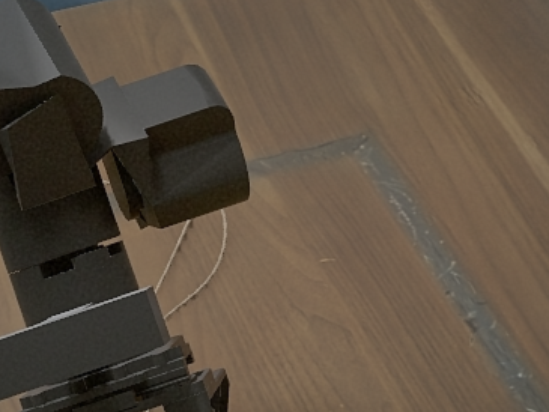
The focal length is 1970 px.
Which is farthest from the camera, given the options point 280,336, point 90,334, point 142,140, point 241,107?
point 241,107

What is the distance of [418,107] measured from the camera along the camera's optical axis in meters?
1.342

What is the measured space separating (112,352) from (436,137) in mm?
523

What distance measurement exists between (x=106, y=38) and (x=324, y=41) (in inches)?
6.14

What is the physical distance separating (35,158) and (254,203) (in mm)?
419

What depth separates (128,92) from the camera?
3.033 feet

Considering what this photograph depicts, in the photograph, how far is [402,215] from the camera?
1.259 metres

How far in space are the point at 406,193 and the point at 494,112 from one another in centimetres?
10.4

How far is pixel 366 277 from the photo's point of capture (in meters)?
1.216

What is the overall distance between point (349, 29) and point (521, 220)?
0.758 ft

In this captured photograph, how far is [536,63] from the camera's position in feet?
4.517

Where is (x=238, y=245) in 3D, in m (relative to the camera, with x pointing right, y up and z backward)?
(-0.023, -0.025, -1.239)

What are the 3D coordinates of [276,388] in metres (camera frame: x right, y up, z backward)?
(0.001, -0.106, -1.146)

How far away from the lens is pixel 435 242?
1239 millimetres

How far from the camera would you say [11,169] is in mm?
871

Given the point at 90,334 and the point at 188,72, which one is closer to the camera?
the point at 90,334

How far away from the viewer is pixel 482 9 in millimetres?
1426

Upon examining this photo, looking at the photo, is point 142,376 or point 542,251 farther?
point 542,251

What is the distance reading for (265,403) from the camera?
1.137 meters

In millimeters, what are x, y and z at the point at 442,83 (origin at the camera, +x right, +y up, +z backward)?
(116, 84, -1362)

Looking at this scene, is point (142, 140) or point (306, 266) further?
point (306, 266)

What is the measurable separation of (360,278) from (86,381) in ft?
1.134

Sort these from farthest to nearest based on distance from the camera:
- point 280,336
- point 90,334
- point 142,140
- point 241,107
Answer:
point 241,107, point 280,336, point 142,140, point 90,334
